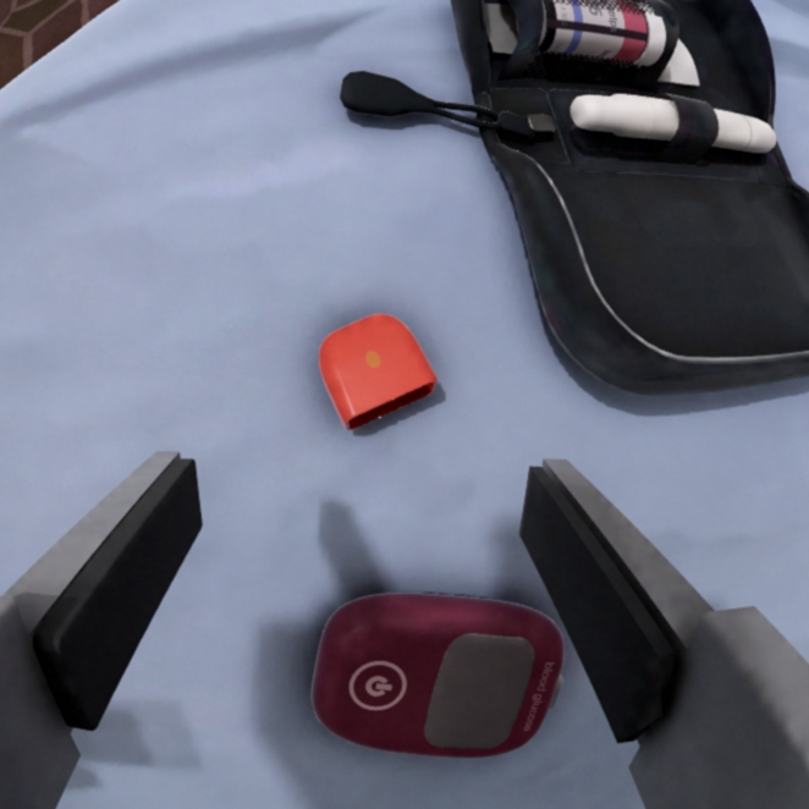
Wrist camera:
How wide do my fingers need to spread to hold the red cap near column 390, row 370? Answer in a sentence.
The red cap near column 390, row 370 is roughly 2.8 cm across.
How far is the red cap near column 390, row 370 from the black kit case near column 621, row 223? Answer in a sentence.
Taking depth into account, the red cap near column 390, row 370 and the black kit case near column 621, row 223 are 9.7 cm apart.
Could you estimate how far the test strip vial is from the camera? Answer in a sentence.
Looking through the camera, the test strip vial is about 12.5 cm away.
